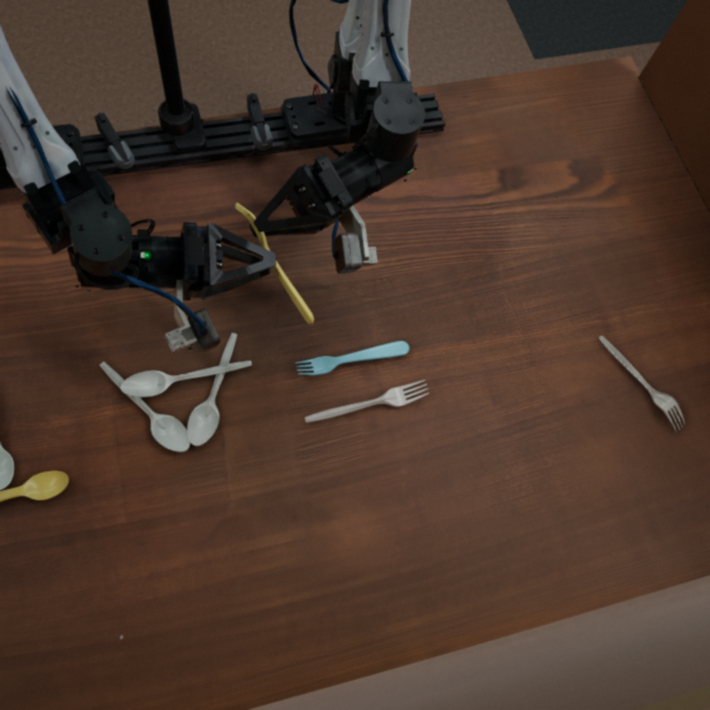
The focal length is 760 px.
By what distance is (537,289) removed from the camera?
1.11 m

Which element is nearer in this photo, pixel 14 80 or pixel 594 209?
pixel 14 80

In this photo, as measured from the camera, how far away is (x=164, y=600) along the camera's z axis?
883mm

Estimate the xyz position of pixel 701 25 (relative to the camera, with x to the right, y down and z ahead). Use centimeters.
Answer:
(51.9, -49.4, 113.7)

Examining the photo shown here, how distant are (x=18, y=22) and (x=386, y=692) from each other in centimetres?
219.7

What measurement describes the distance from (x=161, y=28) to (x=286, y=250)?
326 mm

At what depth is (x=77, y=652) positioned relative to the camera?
2.790ft

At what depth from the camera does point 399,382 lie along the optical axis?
1.03m

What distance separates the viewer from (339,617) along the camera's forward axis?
35.39 inches

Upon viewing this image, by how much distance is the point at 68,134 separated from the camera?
1.06 m

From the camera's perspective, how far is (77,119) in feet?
6.60

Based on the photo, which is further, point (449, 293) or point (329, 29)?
point (329, 29)

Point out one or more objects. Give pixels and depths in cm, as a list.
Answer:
- yellow spoon [32, 487]: 90.8 cm
- white spoon [139, 380]: 97.6 cm
- light blue fork [324, 364]: 101.8 cm
- yellow fork [298, 298]: 85.6 cm
- white fork [397, 393]: 101.4 cm

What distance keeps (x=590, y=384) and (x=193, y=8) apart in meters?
1.75

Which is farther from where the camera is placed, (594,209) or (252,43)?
(252,43)

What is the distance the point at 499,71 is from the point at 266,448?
66.95 inches

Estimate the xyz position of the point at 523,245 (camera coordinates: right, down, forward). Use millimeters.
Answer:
(253, -164, 1136)

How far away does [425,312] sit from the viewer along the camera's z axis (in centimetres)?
107.2
